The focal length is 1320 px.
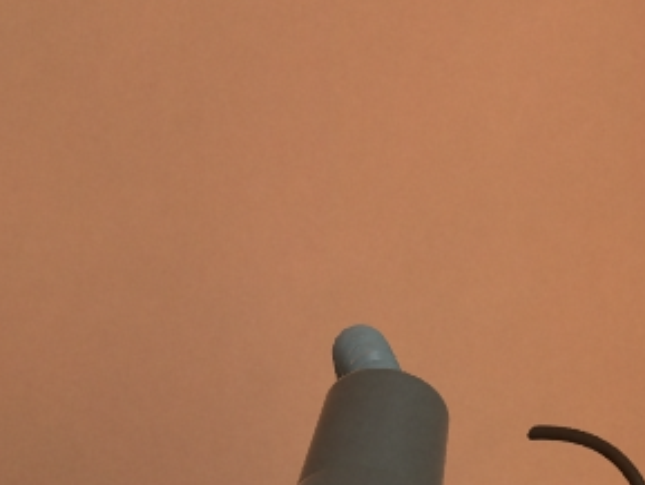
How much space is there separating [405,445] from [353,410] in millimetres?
20

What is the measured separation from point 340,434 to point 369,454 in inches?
0.52

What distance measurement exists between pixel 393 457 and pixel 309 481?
2.5 centimetres

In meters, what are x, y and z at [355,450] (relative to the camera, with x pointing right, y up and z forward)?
(0.010, -0.060, 0.379)

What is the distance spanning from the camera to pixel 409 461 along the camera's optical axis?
38.0cm

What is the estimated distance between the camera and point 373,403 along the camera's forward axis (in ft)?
1.291

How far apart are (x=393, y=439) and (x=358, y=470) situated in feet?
0.055

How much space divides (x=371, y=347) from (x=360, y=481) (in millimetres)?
68

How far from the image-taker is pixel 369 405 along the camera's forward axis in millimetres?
393

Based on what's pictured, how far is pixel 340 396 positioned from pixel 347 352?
3.1cm

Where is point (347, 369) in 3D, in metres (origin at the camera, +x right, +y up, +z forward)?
(0.008, -0.041, 0.427)

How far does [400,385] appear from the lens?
40.0 cm

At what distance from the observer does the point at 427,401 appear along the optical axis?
0.400 m

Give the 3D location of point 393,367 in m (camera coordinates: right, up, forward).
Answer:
(0.023, -0.040, 0.421)

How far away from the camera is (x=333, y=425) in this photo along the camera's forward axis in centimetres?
39.2

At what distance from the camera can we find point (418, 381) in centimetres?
40.4

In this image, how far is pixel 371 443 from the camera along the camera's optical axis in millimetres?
381

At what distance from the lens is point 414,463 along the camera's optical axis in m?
0.380
